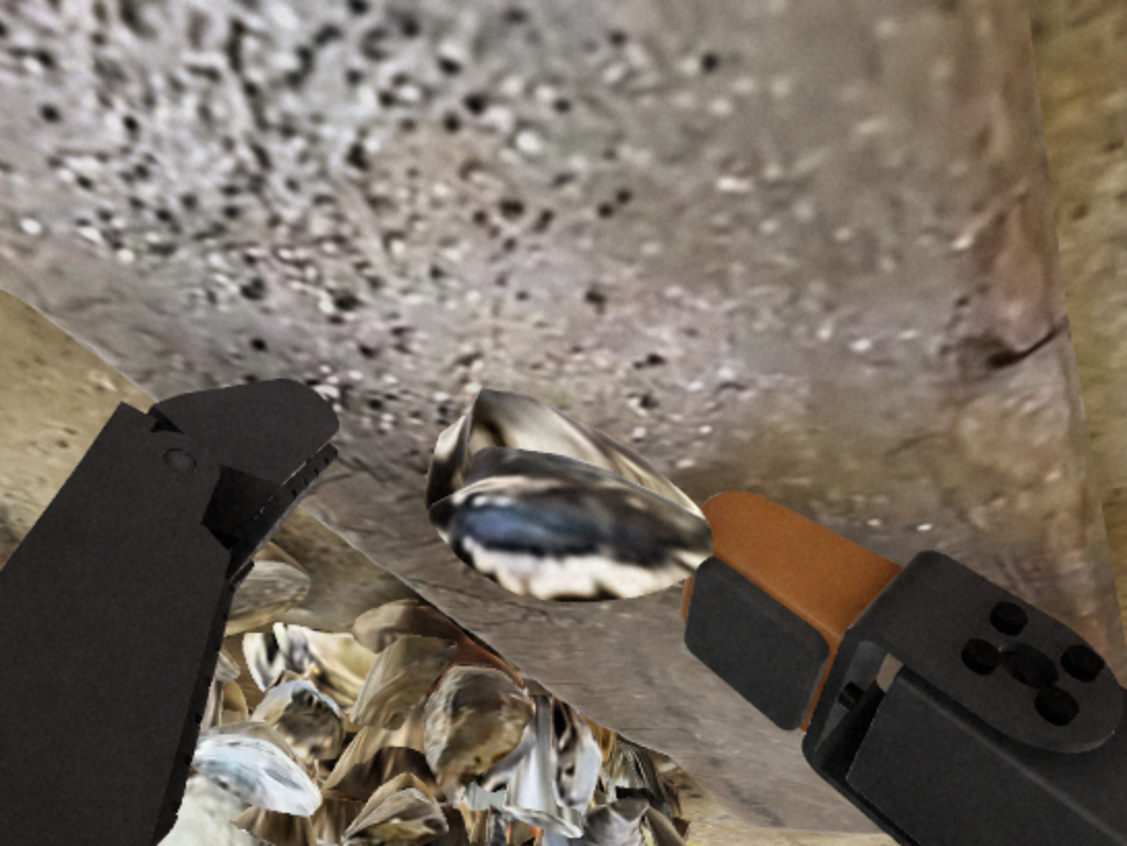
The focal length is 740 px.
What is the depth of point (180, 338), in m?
0.131
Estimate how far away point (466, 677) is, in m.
0.228
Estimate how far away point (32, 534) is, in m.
0.066
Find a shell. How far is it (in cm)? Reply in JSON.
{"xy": [381, 704], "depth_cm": 22.9}
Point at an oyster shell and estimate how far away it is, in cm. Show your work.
Position in the image: (505, 491)
Opposite edges: (436, 448), (686, 578)
Size in the image = √((686 − 436)² + (578 − 448)²) = 282 px
True size ≈ 4.6 cm
Depth = focal length × true size / size in the image = 740 × 4.6 / 282 = 12.1 cm
